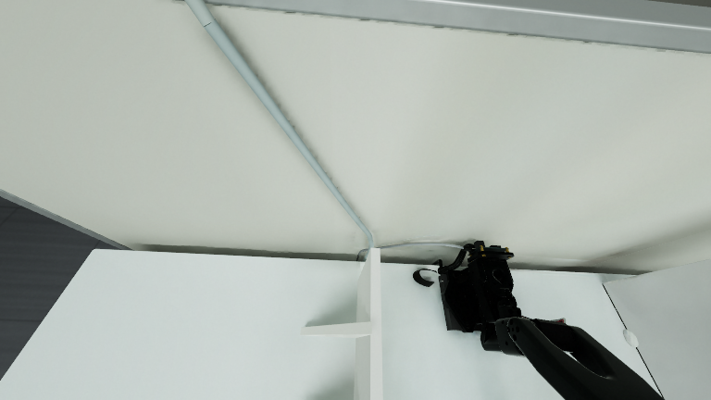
<question>How far does the camera sit from pixel (373, 101)?</question>
<answer>15.9 centimetres</answer>
<question>From the camera, how far is the pale blue cable seen at (267, 102)?</question>
<answer>15.1 centimetres</answer>
<question>Quick one: depth of pixel (239, 336)?</question>
<answer>31.0 centimetres</answer>
<question>Pixel (184, 101) is how far from the camera?</question>
<answer>16.4 centimetres</answer>
